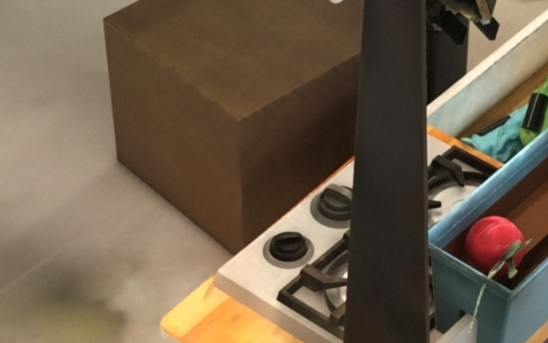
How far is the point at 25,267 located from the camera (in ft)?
8.765

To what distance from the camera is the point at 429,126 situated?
2.007m

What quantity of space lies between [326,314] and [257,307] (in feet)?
0.231

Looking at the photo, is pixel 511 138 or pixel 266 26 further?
pixel 266 26

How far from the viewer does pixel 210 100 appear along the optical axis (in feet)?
8.262

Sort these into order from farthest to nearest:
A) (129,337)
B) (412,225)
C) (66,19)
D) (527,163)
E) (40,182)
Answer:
(66,19) → (40,182) → (129,337) → (527,163) → (412,225)

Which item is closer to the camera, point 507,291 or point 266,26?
point 507,291

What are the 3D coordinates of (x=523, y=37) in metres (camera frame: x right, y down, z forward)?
(0.284, -0.152, 2.134)

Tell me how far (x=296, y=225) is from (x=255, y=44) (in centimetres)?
76.4

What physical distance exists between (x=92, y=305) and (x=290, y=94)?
1.333ft

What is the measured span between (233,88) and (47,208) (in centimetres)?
39.5

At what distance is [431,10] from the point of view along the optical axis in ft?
6.610

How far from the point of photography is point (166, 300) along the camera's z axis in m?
2.617

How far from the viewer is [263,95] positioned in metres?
2.522

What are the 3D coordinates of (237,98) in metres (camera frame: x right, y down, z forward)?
(-0.048, -0.097, 2.518)

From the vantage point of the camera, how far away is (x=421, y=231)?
1.513 m

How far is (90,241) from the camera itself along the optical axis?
2708 mm
